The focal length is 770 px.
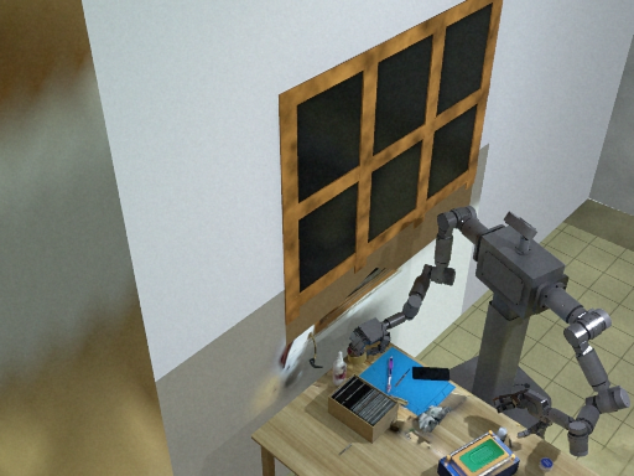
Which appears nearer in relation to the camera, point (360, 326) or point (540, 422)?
point (540, 422)

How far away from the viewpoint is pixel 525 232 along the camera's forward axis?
3.012m

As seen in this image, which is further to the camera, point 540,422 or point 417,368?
point 417,368

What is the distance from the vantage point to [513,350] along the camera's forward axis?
136.04 inches

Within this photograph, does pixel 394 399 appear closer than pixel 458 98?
Yes

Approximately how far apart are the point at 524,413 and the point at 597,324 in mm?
941

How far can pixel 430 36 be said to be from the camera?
123.47 inches

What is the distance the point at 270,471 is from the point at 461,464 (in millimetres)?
826

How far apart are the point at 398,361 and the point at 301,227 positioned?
828mm

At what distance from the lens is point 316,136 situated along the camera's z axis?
9.323ft

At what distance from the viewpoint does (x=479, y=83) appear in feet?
11.964

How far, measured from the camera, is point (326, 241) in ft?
10.536

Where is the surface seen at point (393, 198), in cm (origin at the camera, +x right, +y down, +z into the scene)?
(34.6, -17.7, 349.2)

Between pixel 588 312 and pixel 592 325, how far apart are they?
9.0 centimetres

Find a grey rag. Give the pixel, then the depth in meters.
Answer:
[429, 418], 3.128 meters

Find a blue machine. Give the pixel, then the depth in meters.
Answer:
[451, 462], 2.913 meters

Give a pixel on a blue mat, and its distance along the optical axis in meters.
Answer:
(405, 391), 3.292 meters

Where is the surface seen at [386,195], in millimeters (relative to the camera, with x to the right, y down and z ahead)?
(312, -191, 3433)

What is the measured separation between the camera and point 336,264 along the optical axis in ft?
11.019

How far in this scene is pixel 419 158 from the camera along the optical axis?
3.510 metres

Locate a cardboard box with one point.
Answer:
(386, 419)
